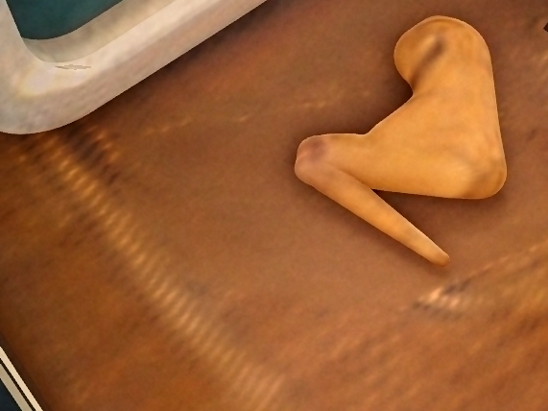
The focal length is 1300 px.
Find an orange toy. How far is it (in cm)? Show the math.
Pixel: (450, 120)
Opposite edges: (363, 219), (485, 42)
Size in the image = √((485 - 363)² + (219 - 42)²) = 215 px
Physical size ≈ 6.1 cm
Depth = focal length × physical size / size in the image = 1300 × 6.1 / 215 = 36.9 cm
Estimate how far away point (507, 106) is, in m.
0.39
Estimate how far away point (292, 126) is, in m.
0.38
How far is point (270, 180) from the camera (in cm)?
37.5
